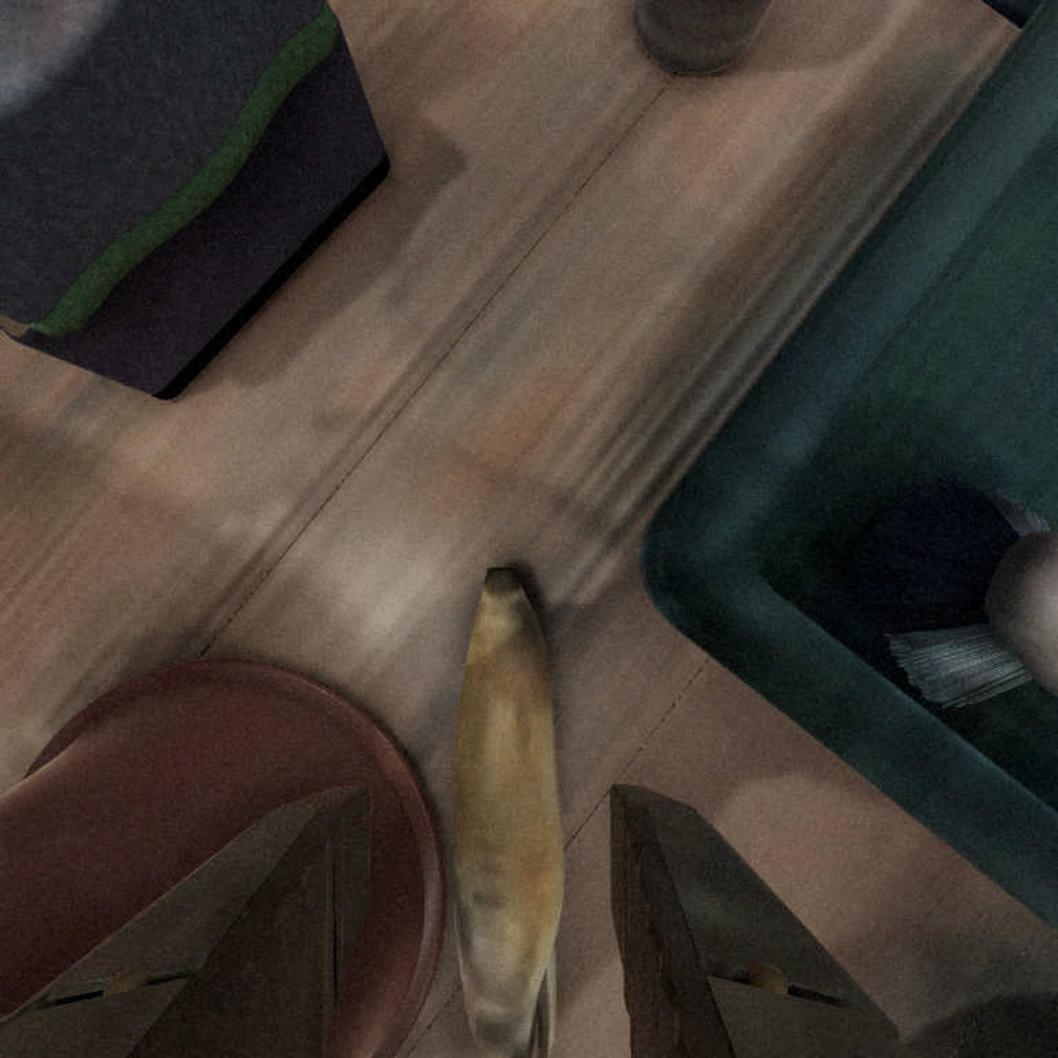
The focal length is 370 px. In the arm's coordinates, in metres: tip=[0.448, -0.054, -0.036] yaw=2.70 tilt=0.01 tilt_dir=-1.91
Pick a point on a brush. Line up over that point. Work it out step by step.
Brush: at (969, 587)
Spot straight below the gripper: (502, 756)
Gap right in the picture ~ 0.134 m
Gap up in the picture ~ 0.048 m
Picture right, in the arm's axes = (cos(yaw), sin(yaw)) = (cos(2.70), sin(2.70)) = (-0.904, 0.427)
Picture up, in the arm's axes = (-sin(yaw), cos(yaw)) = (-0.427, -0.904)
Move = gap right * picture right + gap up * picture up = 0.134 * (-0.904, 0.427) + 0.048 * (-0.427, -0.904) = (-0.142, 0.014) m
Goal = tip + move = (0.448, -0.054) + (-0.142, 0.014) = (0.306, -0.040) m
Distance to move = sqrt((-0.142)**2 + 0.014**2) = 0.143 m
Lined up before the move (within 0.02 m)? 0.143 >= 0.02, so no
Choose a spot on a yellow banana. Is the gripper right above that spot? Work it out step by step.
Yellow banana: at (496, 930)
Spot straight below the gripper: (502, 756)
Gap right in the picture ~ -0.001 m
Gap up in the picture ~ -0.047 m
Picture right, in the arm's axes = (cos(yaw), sin(yaw)) = (cos(2.70), sin(2.70)) = (-0.904, 0.427)
Picture up, in the arm's axes = (-sin(yaw), cos(yaw)) = (-0.427, -0.904)
Move = gap right * picture right + gap up * picture up = -0.001 * (-0.904, 0.427) + (-0.047) * (-0.427, -0.904) = (0.021, 0.042) m
Goal = tip + move = (0.448, -0.054) + (0.021, 0.042) = (0.469, -0.012) m
Distance to move = sqrt(0.021**2 + 0.042**2) = 0.047 m
Lined up (within 0.02 m)? 0.047 >= 0.02, so no
